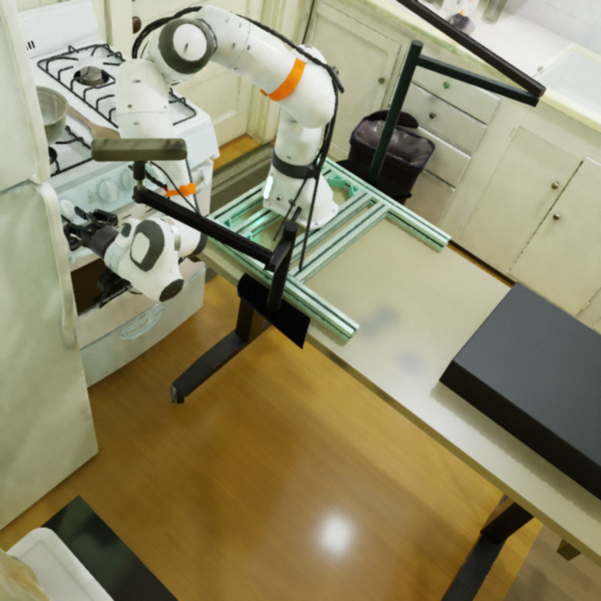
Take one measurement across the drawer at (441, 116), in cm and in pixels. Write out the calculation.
Real size ≈ 13.1 cm
Edges: (434, 130), (449, 104)
Apparent size = √((449 − 434)² + (130 − 104)²) = 30 px
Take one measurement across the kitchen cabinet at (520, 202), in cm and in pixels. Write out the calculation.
Real size ≈ 28.4 cm
Edges: (487, 183), (545, 216)
Apparent size = √((545 − 487)² + (216 − 183)²) = 67 px
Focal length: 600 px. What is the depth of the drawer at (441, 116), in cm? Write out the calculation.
Depth = focal length × real size / apparent size = 600 × 13.1 / 30 = 262.0 cm
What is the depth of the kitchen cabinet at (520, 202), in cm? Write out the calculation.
Depth = focal length × real size / apparent size = 600 × 28.4 / 67 = 254.3 cm
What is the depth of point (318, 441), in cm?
214.6
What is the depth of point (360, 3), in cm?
257.0
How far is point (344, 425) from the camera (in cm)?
220.9
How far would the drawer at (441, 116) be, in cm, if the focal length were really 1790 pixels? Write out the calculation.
Depth = focal length × real size / apparent size = 1790 × 13.1 / 30 = 781.6 cm
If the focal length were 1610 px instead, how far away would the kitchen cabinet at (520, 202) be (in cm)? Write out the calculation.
Depth = focal length × real size / apparent size = 1610 × 28.4 / 67 = 682.4 cm
